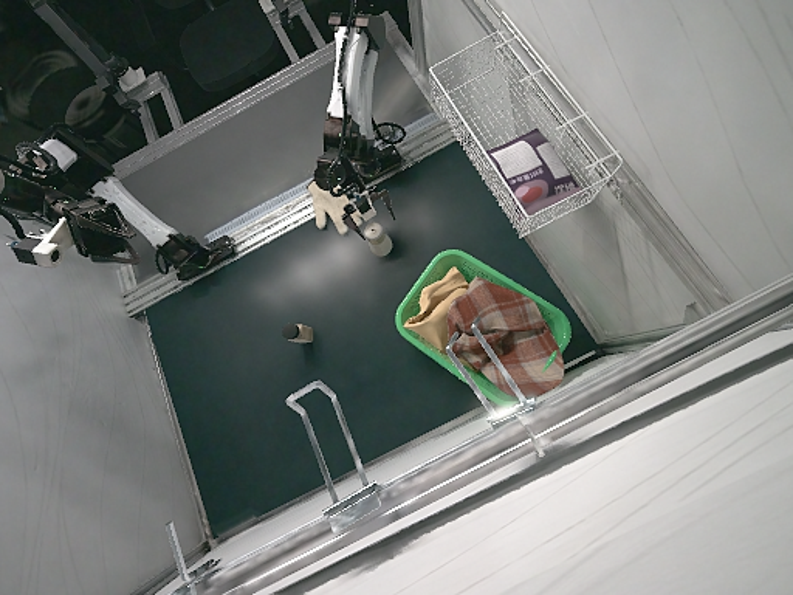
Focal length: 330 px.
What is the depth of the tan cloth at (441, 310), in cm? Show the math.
Actual span ≈ 20.4 cm
Endpoints: (426, 340), (461, 273)
Apparent span = √((461 − 426)² + (340 − 273)²) = 76 px
Distance = focal length × actual span ÷ apparent span = 330 × 20.4 ÷ 76 = 88.6 cm
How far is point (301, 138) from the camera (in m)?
1.122
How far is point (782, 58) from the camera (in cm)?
30.3
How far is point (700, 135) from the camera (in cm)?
40.2
